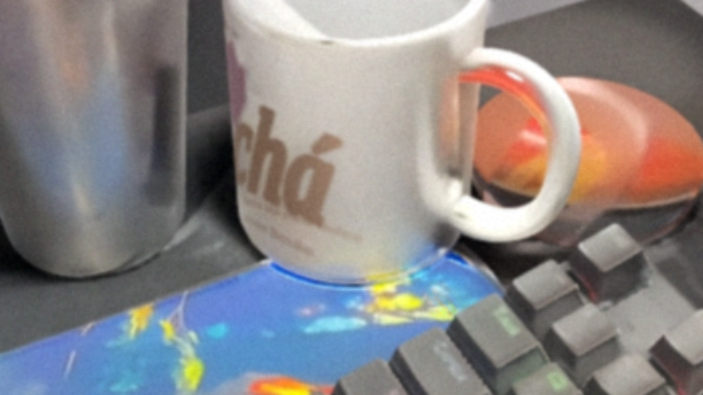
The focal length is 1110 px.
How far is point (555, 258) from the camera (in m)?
0.39
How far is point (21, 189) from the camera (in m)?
0.35
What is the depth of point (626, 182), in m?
0.40
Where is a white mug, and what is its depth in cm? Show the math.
Position in the image: (349, 73)
Edge pixels: (230, 111), (560, 85)
Size in pixels = sqrt((560 - 230)^2 + (111 - 85)^2) = 331 px
Physical size: about 10.4 cm
Distance = focal length * physical size / size in pixels = 1110 * 10.4 / 331 = 34.9 cm
